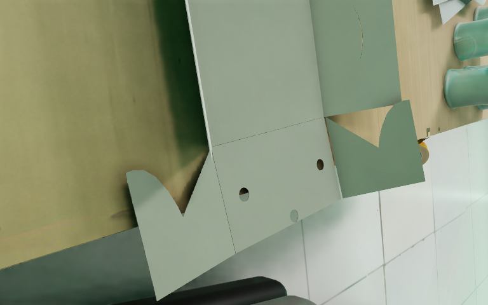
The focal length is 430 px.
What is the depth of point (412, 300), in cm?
115.8
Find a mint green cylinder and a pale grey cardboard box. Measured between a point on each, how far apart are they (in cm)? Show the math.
Mint green cylinder: at (469, 86), depth ≈ 50.7 cm
Pale grey cardboard box: at (312, 46), depth ≈ 33.9 cm
Gap across the image ≈ 21.3 cm
Depth gap = 50.7 − 33.9 = 16.8 cm
Total distance = √(gap across the image² + depth gap²) = √(21.3² + 16.8²) = 27.1 cm
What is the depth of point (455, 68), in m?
0.559
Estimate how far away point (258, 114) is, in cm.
29.6
